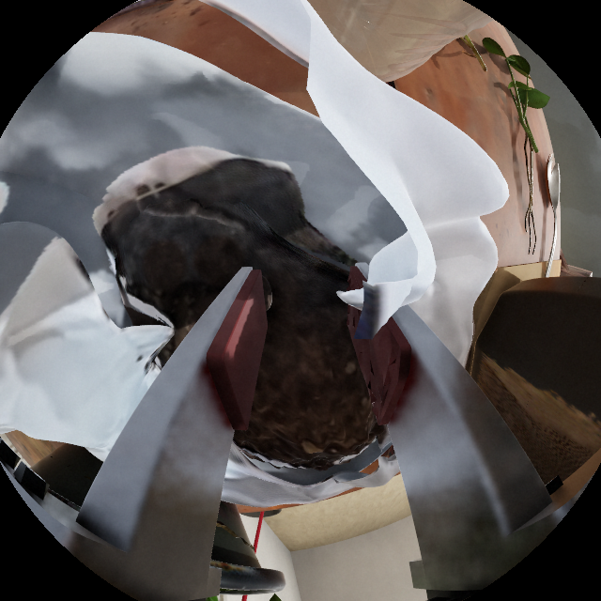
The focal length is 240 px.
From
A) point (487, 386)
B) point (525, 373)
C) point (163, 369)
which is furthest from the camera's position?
point (487, 386)

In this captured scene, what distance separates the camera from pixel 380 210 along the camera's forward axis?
0.271 feet

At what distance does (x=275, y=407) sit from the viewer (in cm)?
10.4

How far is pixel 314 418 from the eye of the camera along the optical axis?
3.93 inches

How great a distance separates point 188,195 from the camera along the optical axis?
92 millimetres

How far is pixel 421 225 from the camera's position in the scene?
17 millimetres

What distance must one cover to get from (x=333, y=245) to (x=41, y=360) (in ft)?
0.430

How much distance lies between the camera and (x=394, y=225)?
0.280 feet

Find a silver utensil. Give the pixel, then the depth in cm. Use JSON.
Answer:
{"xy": [547, 275], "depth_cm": 15.8}

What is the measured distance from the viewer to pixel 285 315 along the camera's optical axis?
4.29 inches

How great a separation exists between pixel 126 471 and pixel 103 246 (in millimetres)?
112

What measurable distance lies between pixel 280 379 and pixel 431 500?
9.0cm

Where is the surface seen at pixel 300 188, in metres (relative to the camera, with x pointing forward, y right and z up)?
(0.091, 0.000, 0.047)

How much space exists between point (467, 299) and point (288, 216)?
3.36 inches

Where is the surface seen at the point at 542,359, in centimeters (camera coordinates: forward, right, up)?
(8.5, 14.7, -3.6)

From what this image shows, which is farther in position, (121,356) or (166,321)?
(166,321)

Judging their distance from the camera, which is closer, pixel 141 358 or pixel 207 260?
pixel 141 358

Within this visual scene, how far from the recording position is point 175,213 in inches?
3.67
